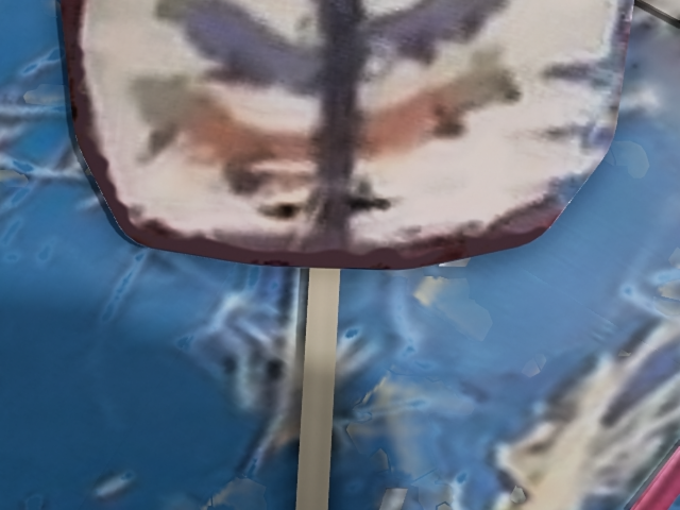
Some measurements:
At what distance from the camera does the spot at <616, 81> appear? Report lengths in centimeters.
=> 13.6 centimeters
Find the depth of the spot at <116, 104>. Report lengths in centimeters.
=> 12.8 centimeters
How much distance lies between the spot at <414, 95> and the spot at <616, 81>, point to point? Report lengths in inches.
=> 2.3 inches
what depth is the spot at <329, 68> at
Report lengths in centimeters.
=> 13.2 centimeters
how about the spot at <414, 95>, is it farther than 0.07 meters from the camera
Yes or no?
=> yes
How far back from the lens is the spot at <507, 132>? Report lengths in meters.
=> 0.133 meters
